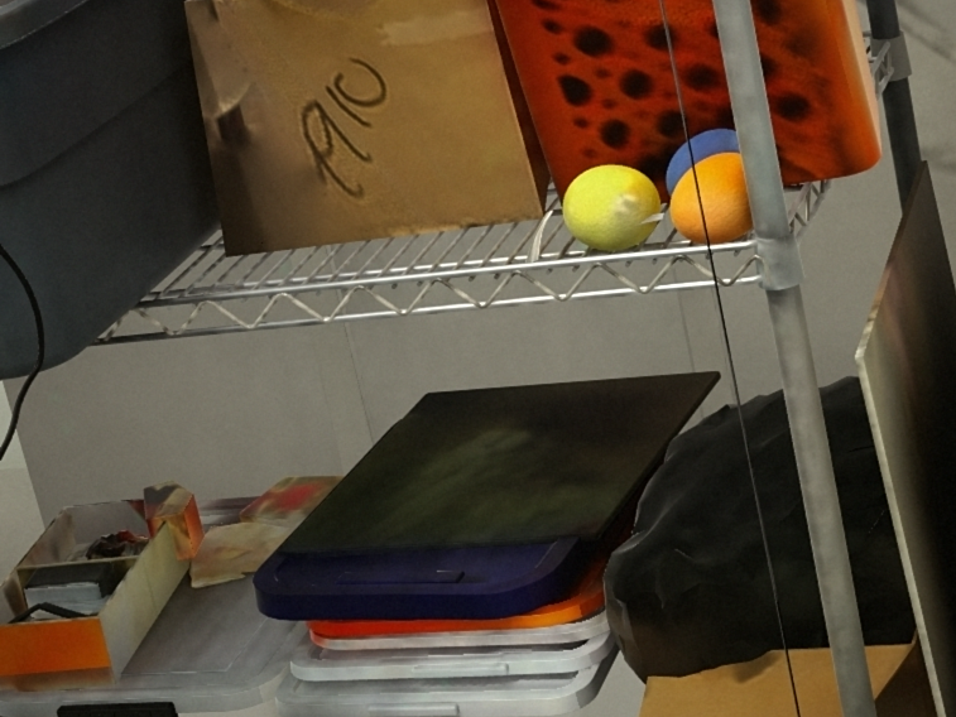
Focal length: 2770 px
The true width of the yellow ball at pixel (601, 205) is 0.07 metres.
